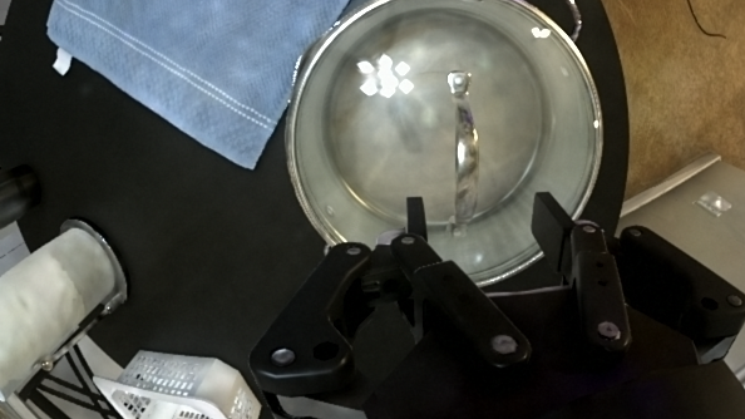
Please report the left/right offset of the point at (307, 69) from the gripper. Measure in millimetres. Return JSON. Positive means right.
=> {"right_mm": -104}
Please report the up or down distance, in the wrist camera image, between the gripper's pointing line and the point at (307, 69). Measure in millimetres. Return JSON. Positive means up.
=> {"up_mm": 60}
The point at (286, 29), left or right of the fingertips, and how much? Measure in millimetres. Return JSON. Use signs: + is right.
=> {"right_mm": -155}
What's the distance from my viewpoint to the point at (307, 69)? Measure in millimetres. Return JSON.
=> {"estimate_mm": 246}
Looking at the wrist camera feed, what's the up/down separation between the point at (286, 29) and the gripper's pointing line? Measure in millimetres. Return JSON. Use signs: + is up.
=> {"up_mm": 96}
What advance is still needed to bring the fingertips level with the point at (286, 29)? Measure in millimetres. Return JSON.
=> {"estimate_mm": 211}
